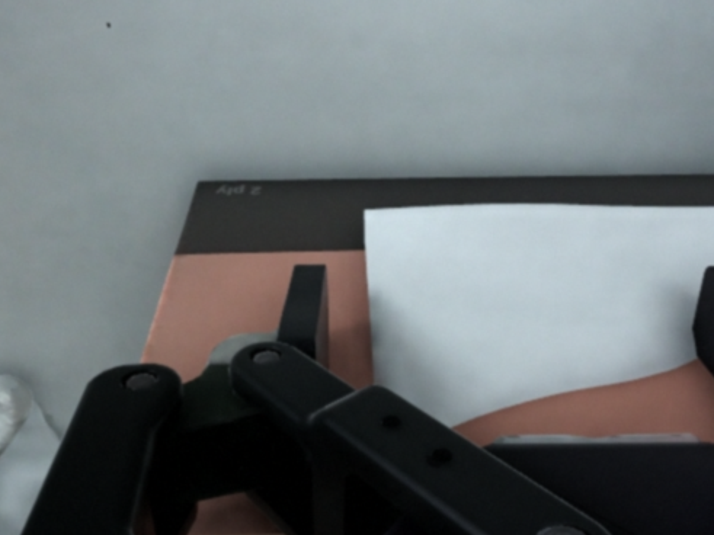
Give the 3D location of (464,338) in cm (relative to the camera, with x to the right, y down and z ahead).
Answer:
(2.4, 1.6, 15.4)

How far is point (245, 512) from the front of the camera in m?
0.129

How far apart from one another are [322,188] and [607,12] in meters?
0.095

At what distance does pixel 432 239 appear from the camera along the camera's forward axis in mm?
171

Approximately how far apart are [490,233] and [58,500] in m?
0.117

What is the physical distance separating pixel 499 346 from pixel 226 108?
109 mm

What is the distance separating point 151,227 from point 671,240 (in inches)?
6.24

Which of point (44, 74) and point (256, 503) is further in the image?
point (44, 74)

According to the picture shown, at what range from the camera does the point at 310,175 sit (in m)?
0.221

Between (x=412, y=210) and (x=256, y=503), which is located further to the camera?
(x=412, y=210)

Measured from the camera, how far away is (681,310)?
16.1 cm

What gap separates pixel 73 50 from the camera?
0.643 feet

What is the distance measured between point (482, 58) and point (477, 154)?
0.031 m

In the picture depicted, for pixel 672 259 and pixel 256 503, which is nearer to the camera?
pixel 256 503

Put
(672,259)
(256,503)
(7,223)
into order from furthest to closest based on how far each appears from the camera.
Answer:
(7,223)
(672,259)
(256,503)

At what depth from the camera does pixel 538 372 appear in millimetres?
150

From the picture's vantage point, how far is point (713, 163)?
8.61 inches

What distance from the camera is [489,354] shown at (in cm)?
15.2

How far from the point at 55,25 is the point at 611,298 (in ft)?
0.526

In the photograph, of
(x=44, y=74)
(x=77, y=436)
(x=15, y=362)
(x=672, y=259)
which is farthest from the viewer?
(x=15, y=362)

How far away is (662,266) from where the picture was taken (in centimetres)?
16.8

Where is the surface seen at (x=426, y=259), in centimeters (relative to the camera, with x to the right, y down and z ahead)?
(1.7, -0.2, 16.6)

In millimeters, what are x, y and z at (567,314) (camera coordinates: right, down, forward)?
(48, 11, 157)
